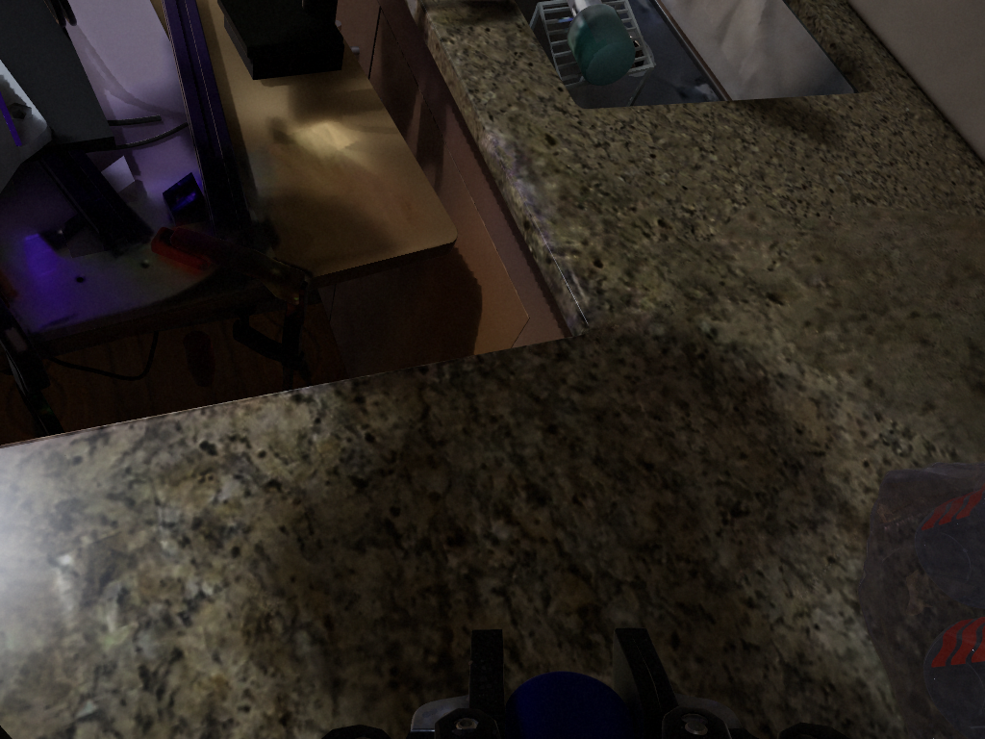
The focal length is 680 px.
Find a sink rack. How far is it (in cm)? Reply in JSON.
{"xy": [541, 11], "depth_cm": 67.5}
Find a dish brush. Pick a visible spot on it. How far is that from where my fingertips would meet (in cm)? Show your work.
Where the fingertips would meet: pixel (557, 670), depth ≈ 16.8 cm
Dish brush: pixel (592, 51), depth ≈ 60.2 cm
Forward = object depth − fingertip depth = 60.2 − 16.8 = 43.4 cm
Right of the fingertips ≈ 7.2 cm
Down from the fingertips ≈ -35.7 cm
Total distance = √(forward² + right² + down²) = √(43.4² + 7.2² + (-35.7)²) = 56.7 cm
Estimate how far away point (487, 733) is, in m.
0.120
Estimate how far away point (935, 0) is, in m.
0.723
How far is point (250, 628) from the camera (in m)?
0.312
